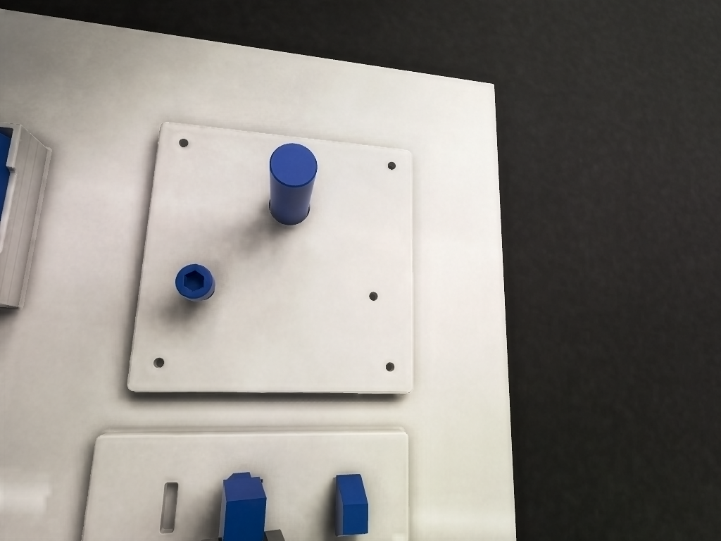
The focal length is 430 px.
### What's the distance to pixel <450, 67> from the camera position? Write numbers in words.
Two hundred thirty-one millimetres

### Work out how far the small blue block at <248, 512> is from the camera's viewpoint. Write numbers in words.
One hundred thirty millimetres

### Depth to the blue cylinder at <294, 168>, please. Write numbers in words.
One hundred forty-three millimetres

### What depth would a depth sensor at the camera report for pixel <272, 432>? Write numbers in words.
One hundred sixty-seven millimetres

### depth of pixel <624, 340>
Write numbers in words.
Two hundred eighteen millimetres

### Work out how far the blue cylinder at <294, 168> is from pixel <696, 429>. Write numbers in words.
Two hundred thirty-six millimetres

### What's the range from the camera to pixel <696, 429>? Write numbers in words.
Two hundred sixteen millimetres

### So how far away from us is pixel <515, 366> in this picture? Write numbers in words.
Two hundred four millimetres

